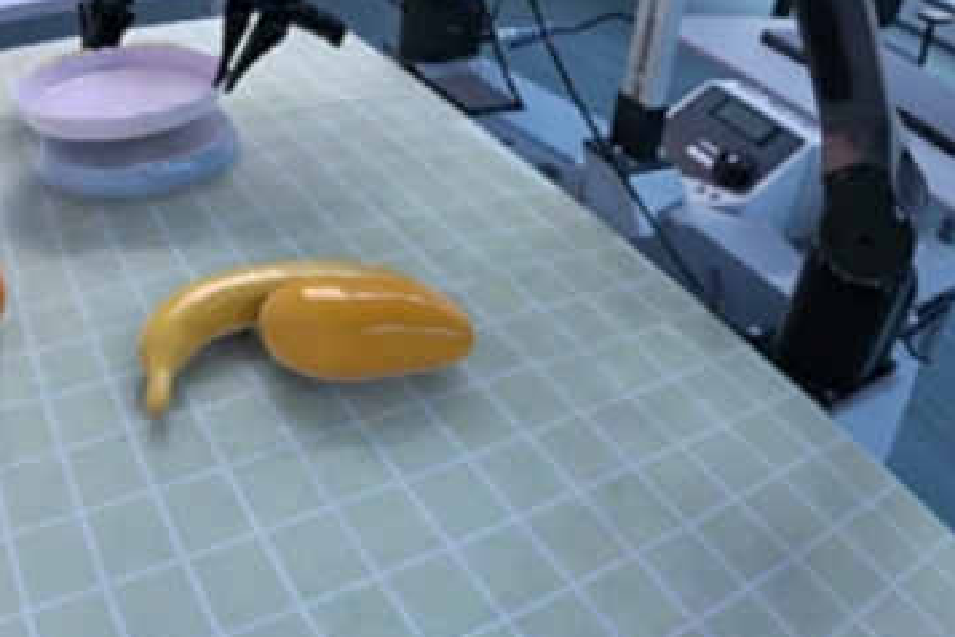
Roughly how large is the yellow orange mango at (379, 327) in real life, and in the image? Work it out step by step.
Physical size: about 12.4 cm
Edge pixels: (254, 327), (472, 327)
Apparent size = 472 - 254 = 218 px
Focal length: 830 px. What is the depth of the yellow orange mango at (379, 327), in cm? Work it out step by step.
Distance = focal length * physical size / apparent size = 830 * 12.4 / 218 = 47.2 cm
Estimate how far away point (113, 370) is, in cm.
46.2
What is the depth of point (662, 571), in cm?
39.0
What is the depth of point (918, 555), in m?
0.411
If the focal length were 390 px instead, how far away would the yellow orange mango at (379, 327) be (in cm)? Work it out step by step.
Distance = focal length * physical size / apparent size = 390 * 12.4 / 218 = 22.2 cm
